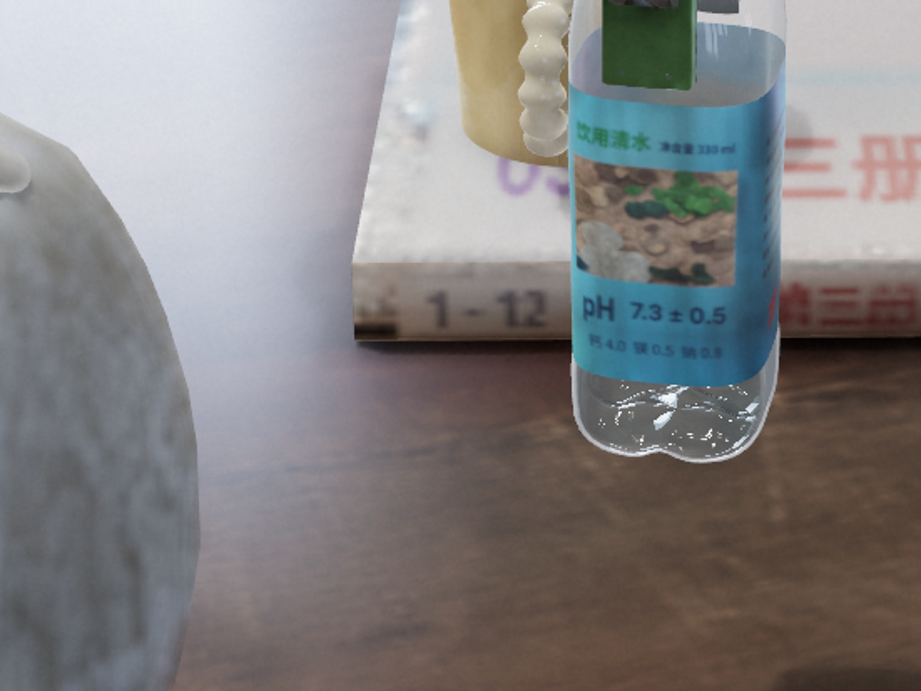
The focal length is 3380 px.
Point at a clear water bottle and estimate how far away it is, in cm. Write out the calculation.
Location: (667, 230)
Edge pixels: (568, 177), (781, 177)
Size in pixels = 781 − 568 = 213 px
Actual size ≈ 5.6 cm
Depth = focal length × actual size ÷ size in pixels = 3380 × 5.6 ÷ 213 = 88.9 cm
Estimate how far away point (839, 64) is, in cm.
127.5
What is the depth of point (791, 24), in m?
1.310
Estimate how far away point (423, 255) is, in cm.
112.4
